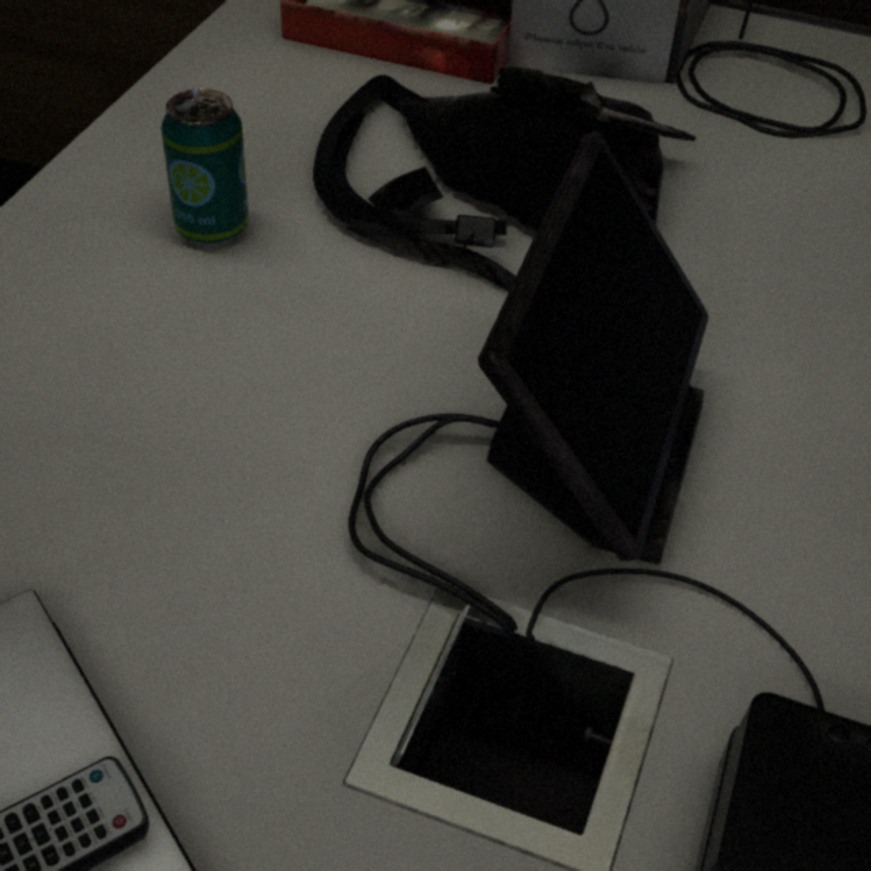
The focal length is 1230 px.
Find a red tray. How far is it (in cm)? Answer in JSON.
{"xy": [296, 25], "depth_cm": 131.4}
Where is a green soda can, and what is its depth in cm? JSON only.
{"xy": [203, 147], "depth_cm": 99.1}
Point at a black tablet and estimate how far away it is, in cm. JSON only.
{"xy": [611, 327], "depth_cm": 81.3}
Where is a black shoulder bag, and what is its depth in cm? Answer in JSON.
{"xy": [500, 155], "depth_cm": 112.1}
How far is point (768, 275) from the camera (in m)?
1.07
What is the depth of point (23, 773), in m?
0.69
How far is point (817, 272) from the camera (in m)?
1.07
